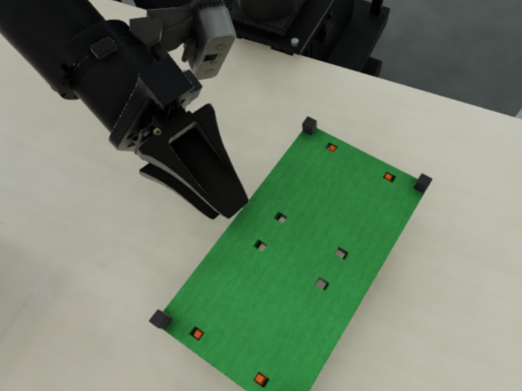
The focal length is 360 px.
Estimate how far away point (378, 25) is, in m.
1.18
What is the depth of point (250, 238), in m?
0.28
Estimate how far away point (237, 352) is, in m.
0.25
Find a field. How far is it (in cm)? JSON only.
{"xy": [249, 287], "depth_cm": 26.4}
